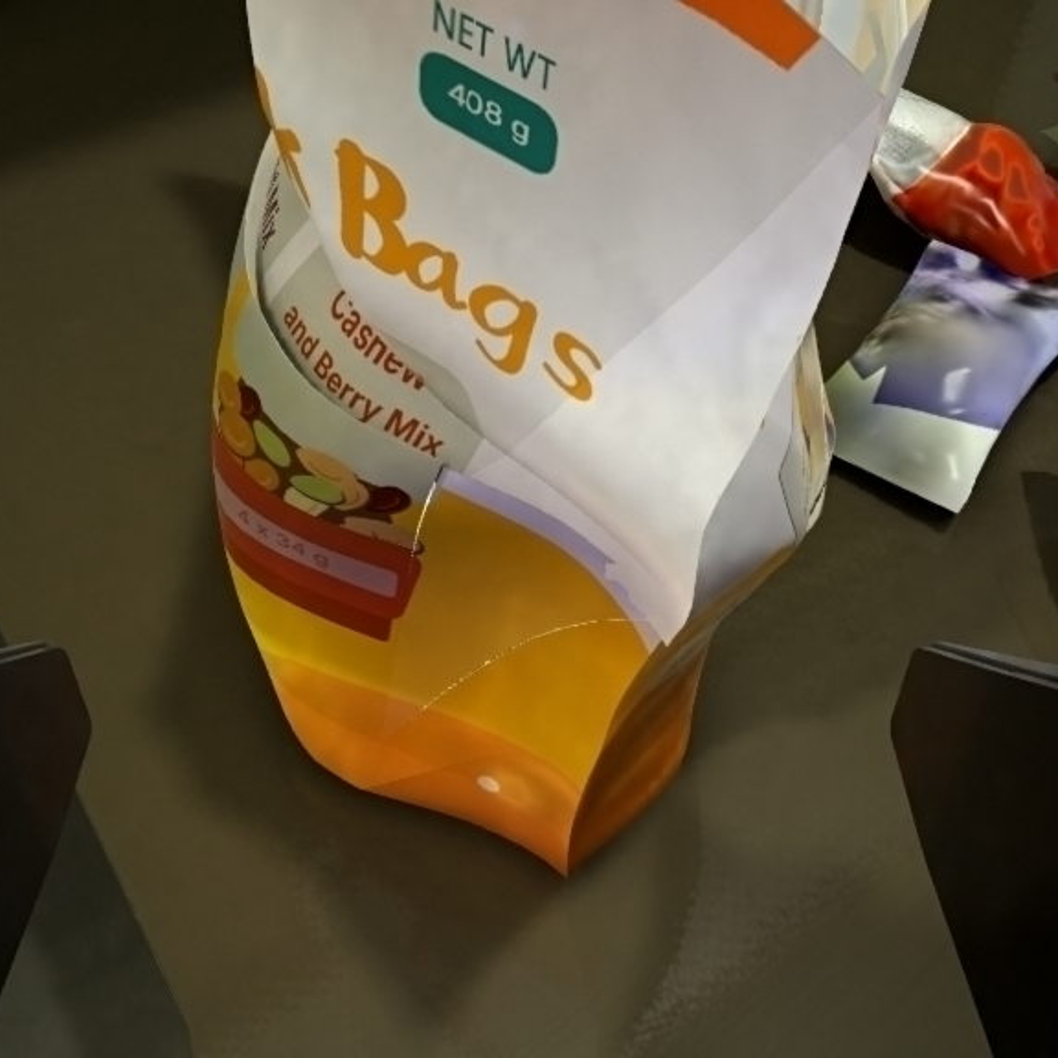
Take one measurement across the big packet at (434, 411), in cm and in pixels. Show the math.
Physical size ~ 13.0 cm
Edge pixels: (213, 393), (833, 446)
Apparent size = sqrt((833 - 213)**2 + (446 - 393)**2) = 622 px
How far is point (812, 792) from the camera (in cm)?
32.3
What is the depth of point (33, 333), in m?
0.424
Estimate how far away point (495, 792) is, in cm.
30.1
